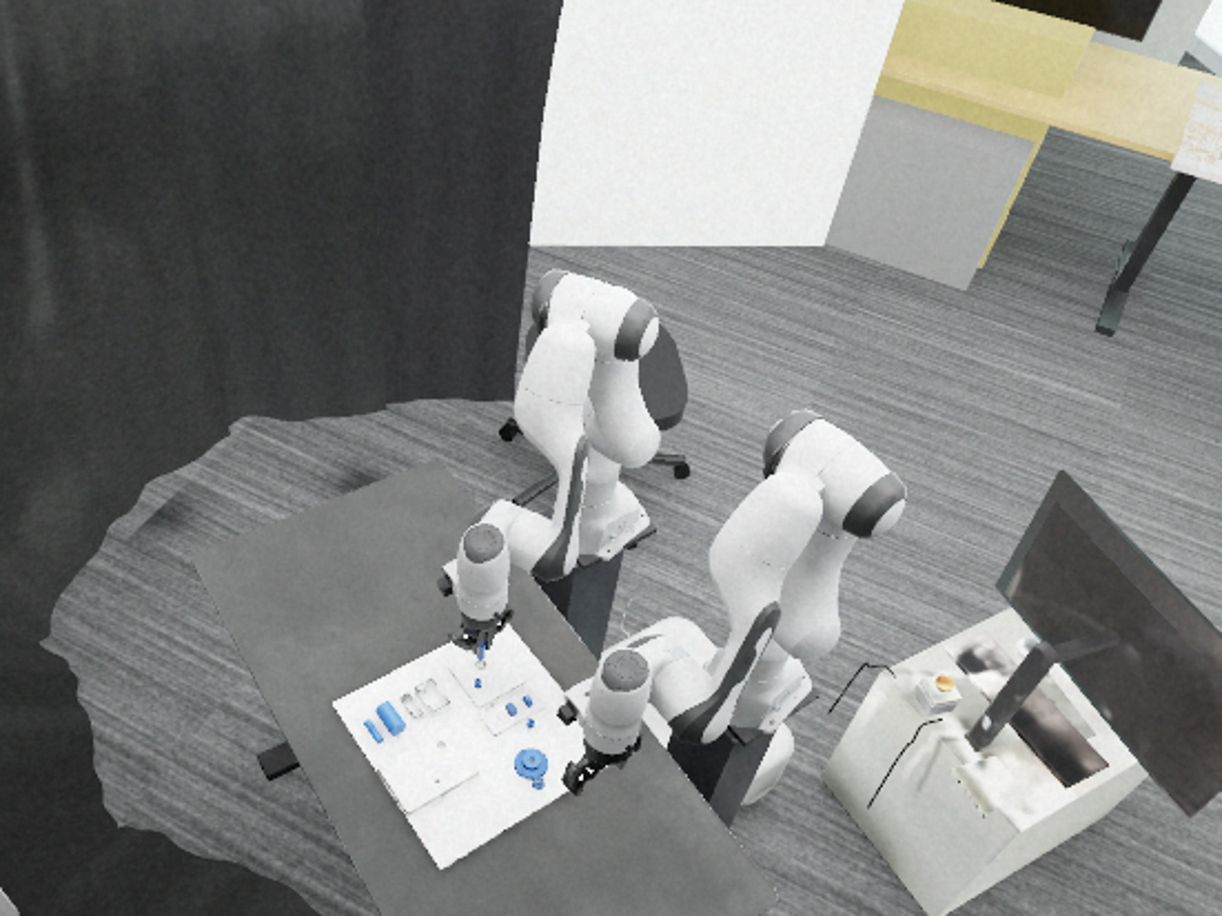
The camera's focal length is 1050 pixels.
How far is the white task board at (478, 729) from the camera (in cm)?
203.1
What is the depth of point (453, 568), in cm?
185.7
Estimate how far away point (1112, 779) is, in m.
2.27
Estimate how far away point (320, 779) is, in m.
1.88
